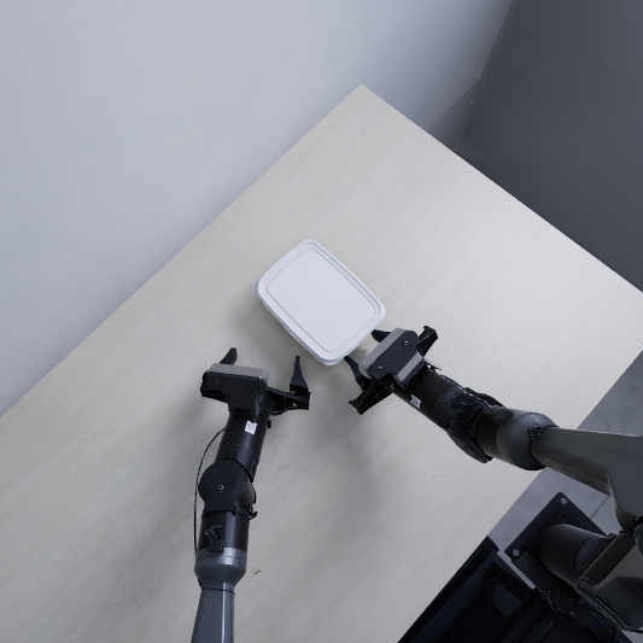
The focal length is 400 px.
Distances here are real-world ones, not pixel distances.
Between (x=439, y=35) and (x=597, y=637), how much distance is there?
1.161 metres

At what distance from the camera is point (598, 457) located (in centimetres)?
29.0

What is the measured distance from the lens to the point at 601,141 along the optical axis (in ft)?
4.201

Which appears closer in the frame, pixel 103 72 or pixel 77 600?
pixel 103 72

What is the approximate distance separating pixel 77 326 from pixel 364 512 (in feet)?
1.818

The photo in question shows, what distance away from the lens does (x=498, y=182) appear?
1657mm

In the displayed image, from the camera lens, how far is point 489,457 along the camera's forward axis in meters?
0.435

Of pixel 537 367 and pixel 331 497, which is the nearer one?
pixel 331 497

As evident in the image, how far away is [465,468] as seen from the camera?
2.009ft

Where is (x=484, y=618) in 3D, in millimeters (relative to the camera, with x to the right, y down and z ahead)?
(381, 700, 876)

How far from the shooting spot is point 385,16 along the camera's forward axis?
2.533 feet

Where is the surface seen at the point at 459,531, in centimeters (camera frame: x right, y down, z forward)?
(20.8, 32.3, 58.3)

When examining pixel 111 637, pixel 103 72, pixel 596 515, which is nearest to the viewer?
pixel 103 72

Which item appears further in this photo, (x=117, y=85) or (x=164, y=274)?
(x=164, y=274)

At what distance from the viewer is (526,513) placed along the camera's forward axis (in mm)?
1265

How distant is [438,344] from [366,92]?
518mm

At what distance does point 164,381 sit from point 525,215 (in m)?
0.694

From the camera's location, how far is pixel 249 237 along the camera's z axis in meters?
0.745

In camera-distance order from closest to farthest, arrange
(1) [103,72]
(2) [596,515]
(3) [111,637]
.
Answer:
(1) [103,72], (3) [111,637], (2) [596,515]

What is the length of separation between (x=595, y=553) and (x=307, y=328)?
1.538 ft

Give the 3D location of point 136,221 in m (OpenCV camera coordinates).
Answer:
(-0.277, -0.143, 0.613)

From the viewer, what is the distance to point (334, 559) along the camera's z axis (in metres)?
0.570

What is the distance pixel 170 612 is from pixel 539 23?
159.8 cm
